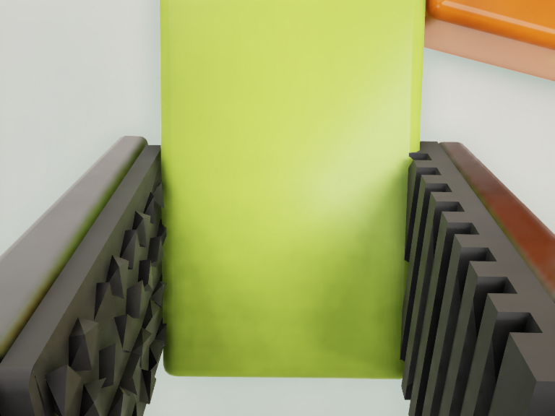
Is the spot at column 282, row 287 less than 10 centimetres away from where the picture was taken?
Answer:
yes
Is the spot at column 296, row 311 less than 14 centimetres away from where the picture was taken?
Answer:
yes
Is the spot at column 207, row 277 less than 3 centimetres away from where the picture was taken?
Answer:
no
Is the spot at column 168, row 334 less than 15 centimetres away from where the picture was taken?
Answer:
yes
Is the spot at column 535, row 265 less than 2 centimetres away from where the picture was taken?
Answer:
no
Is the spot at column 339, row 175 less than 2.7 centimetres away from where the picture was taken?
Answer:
no
